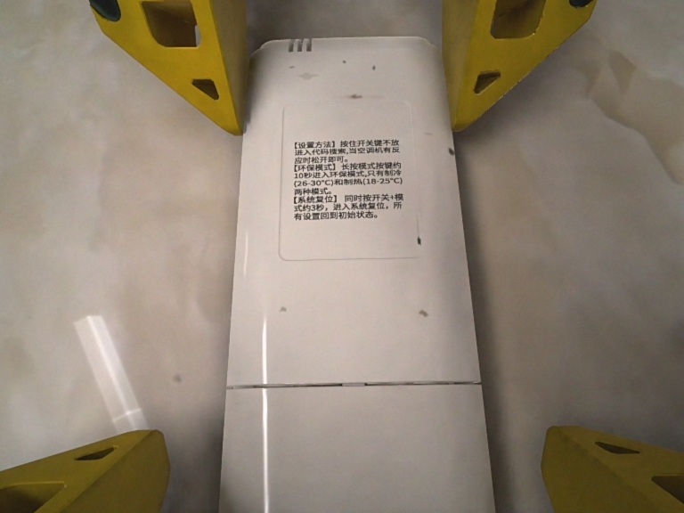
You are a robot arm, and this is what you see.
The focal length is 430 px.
So how far is the white remote control located at (387,287) from the surface at (382,392), in millimetres? 22 millimetres
what is distance of the white remote control located at (387,287) to the camera
(Unit: millimetres) 92 millimetres
Which is the far one, the surface at (339,314) or the surface at (183,166)? The surface at (183,166)
From the camera, how far is the surface at (586,109), in millimetres? 128 millimetres
The surface at (339,314) is how far from the surface at (283,206), in millimetres? 28 millimetres
What's the range from the camera to the surface at (382,392), in millimetres? 85 millimetres
